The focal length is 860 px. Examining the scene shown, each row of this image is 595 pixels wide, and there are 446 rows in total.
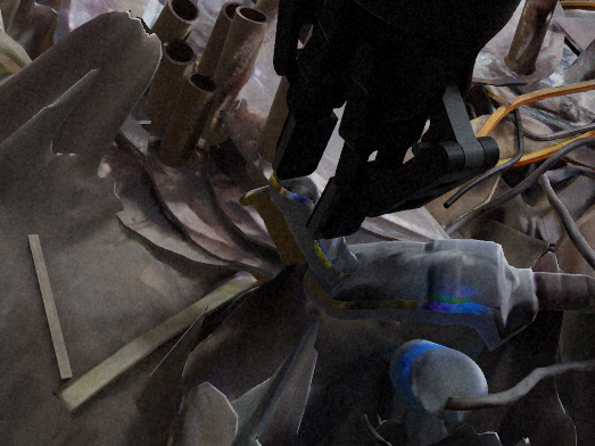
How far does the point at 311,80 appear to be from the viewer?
35.9 centimetres

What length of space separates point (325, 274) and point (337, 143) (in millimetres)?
143

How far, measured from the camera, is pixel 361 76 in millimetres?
322

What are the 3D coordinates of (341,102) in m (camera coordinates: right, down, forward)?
(0.020, -0.054, 0.388)

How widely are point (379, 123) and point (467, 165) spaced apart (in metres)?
0.06

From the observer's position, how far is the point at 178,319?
1.886 ft

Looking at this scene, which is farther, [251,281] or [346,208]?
[251,281]

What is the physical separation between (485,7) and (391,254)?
11.57 inches

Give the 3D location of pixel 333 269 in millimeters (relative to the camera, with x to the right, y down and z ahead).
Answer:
(23, 29, 550)

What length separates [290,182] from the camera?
0.50 meters

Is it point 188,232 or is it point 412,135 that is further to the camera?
point 188,232

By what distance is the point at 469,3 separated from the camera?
28.2 cm

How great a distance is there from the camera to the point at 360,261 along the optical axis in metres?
0.57

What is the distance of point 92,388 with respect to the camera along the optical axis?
20.60 inches

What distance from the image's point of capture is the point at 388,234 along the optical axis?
2.020 feet

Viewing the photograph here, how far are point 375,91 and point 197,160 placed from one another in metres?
0.34

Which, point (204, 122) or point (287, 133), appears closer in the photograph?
point (287, 133)
